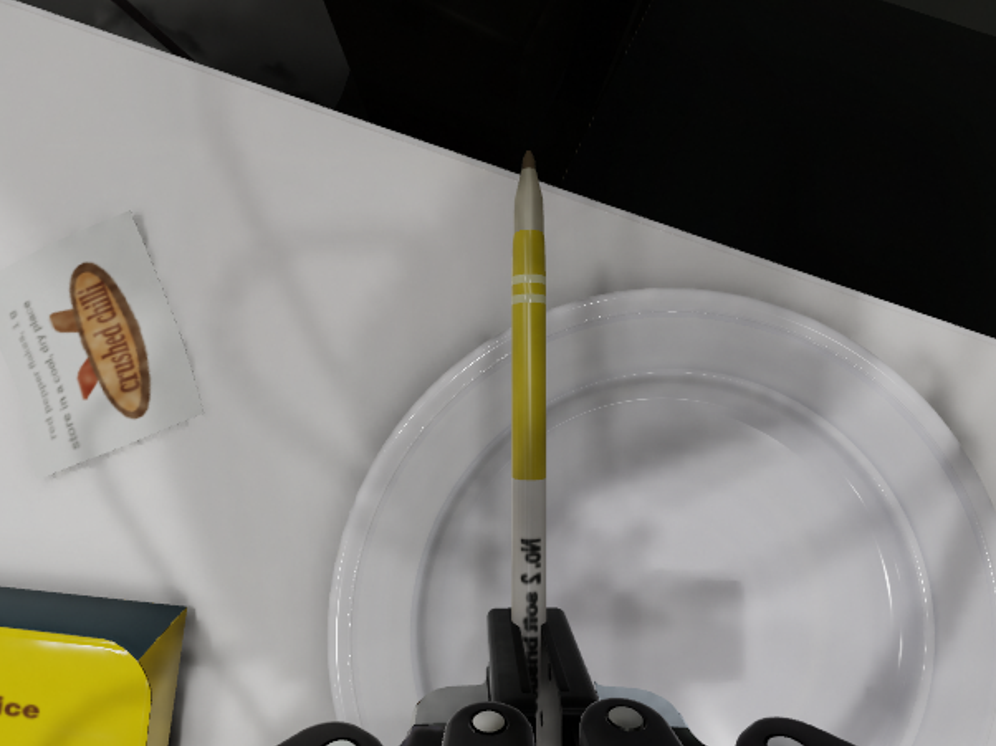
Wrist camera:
Query: So is the pepper packet left of the fingers, or right of them?
Result: left
Query: To have my jaws aim straight at the pepper packet, which way in my camera view: up or down?
Result: up
Query: From the tips of the fingers, how far forward along the approach axis is the pepper packet? Give it in centimetres.
Result: 3.5
